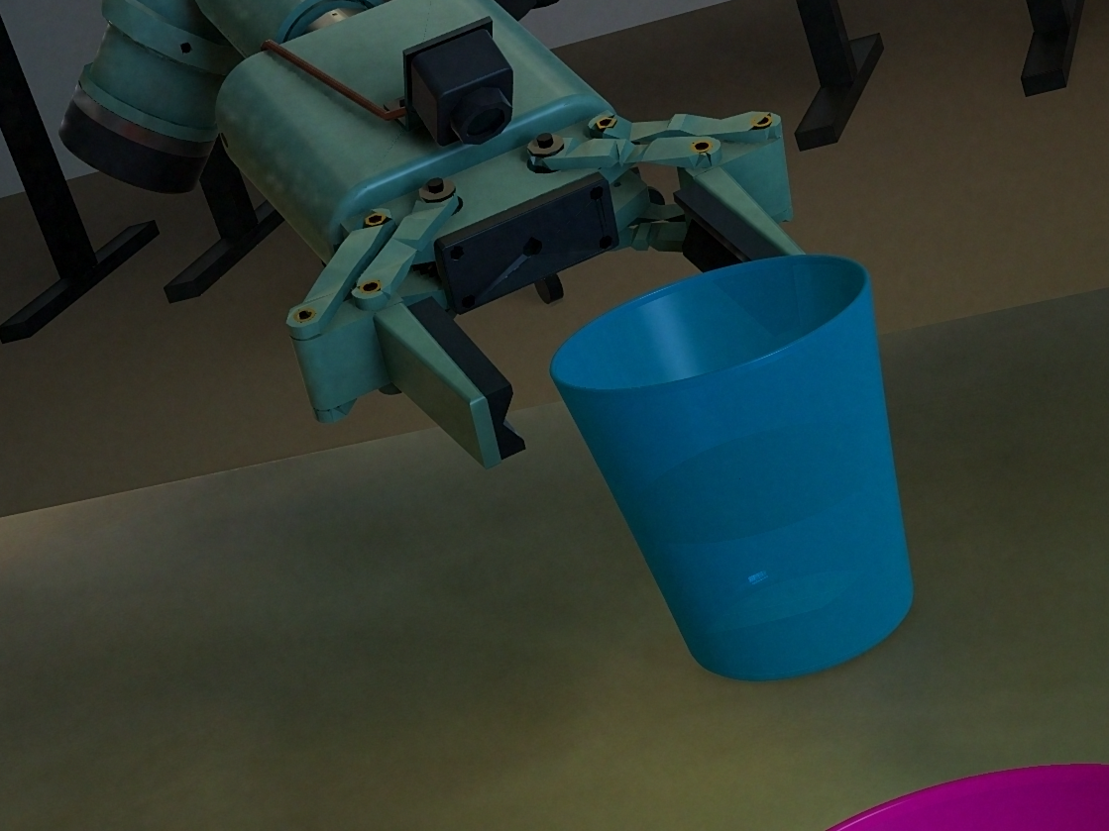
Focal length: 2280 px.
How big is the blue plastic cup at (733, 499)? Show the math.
True size: about 10.5 cm
Opposite edges: (702, 273), (759, 681)
Apparent size = sqrt((759 - 702)^2 + (681 - 273)^2) = 412 px
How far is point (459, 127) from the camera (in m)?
0.63
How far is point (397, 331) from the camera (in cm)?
59.9
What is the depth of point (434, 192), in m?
0.64
